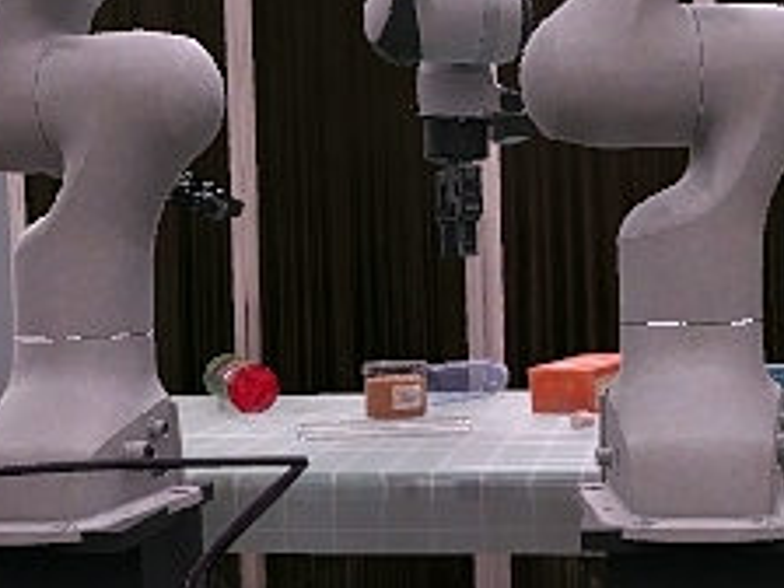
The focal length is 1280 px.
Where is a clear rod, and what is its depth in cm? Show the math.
Pixel: (327, 432)
Edges: (298, 432), (472, 425)
Size in pixels = sqrt((472 - 298)^2 + (432 - 425)^2) = 174 px
Real size ≈ 19.5 cm
Distance from the camera = focal length * real size / size in pixels = 1280 * 19.5 / 174 = 143.4 cm
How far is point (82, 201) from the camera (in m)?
1.011
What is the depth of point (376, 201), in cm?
216.4
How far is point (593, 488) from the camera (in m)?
1.022
